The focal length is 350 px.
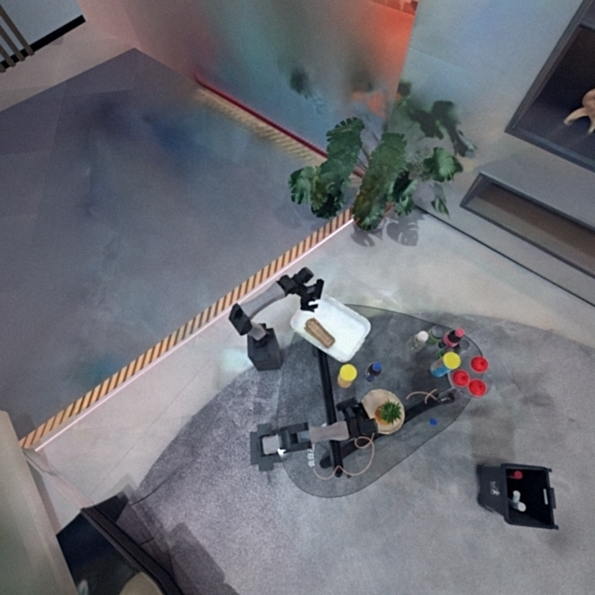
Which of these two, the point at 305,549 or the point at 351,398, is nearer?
the point at 351,398

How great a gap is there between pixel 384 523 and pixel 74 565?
58.18 inches

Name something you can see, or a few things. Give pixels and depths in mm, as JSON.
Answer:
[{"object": "potted plant", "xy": [371, 212], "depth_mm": 1883}, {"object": "brown rounded block", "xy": [320, 332], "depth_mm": 1754}, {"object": "yellow pineapple", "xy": [388, 414], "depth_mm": 1451}, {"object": "black trash bin", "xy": [500, 485], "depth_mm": 1599}]

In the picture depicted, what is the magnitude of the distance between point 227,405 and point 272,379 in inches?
11.89

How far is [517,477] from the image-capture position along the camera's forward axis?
1563 millimetres

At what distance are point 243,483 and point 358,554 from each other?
669 millimetres

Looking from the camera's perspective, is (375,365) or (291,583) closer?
(375,365)

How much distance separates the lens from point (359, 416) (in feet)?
4.878

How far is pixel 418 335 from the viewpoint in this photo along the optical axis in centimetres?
157.2

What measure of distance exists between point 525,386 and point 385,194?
137.3 cm

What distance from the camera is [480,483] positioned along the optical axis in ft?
5.935

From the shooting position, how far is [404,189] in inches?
66.88

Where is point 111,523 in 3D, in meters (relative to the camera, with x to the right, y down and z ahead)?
(-0.956, 1.162, 1.795)

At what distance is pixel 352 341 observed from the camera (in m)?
1.772

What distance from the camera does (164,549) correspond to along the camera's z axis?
69.26 inches

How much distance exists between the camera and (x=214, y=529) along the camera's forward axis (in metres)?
1.787

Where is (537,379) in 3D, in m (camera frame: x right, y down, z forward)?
(1.407, 0.478, 2.041)

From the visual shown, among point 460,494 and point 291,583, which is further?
point 460,494
